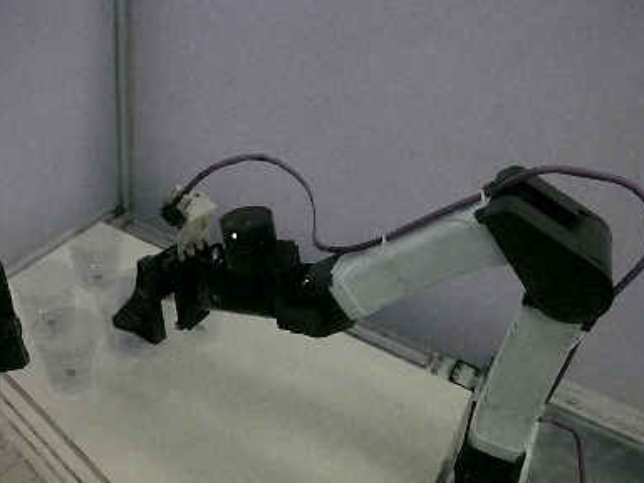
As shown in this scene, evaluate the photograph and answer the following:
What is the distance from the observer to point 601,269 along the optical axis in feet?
1.710

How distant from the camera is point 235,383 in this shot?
2.946 feet

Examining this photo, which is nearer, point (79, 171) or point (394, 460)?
point (394, 460)

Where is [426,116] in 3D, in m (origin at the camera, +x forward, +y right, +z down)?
(0.914, 0.147, -0.176)

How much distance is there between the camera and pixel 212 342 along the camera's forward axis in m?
0.954

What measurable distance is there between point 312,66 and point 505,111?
28.4 cm

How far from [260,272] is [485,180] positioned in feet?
1.311

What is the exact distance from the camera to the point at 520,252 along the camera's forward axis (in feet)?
1.758

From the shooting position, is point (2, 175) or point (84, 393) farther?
point (2, 175)

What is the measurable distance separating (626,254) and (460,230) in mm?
430

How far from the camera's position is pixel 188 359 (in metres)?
0.919

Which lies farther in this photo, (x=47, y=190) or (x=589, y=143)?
(x=47, y=190)

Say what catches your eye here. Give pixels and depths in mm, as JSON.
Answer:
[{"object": "clear cup", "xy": [54, 337], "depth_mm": 844}]

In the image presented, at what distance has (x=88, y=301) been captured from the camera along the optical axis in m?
0.982

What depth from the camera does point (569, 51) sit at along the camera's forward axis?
797mm

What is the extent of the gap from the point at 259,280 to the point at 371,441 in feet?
1.006

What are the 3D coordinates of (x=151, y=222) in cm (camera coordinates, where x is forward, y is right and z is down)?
(125.7, -33.6, -3.8)

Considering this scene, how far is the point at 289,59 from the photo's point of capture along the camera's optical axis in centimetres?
96.3
